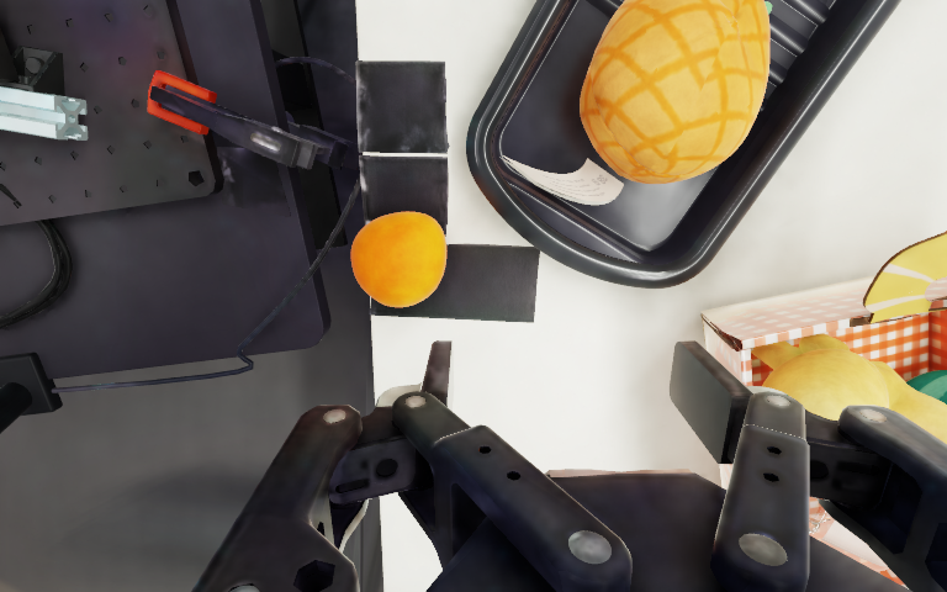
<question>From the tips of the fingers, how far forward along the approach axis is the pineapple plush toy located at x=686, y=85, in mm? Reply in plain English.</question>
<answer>Around 55 millimetres forward.</answer>
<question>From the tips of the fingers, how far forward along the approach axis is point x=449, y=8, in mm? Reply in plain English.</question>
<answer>Around 149 millimetres forward.</answer>
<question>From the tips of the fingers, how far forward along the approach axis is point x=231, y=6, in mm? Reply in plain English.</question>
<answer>Around 199 millimetres forward.</answer>
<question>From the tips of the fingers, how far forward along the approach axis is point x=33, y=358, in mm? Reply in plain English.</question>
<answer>Around 184 millimetres forward.</answer>
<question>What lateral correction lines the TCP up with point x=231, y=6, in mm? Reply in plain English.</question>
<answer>About 184 millimetres to the left, I think.</answer>
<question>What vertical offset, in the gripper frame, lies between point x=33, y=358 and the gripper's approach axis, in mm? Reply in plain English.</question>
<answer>93 millimetres down.</answer>
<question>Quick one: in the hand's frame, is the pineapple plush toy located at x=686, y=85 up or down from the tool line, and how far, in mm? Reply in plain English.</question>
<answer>It's 91 millimetres up in the gripper's frame.</answer>
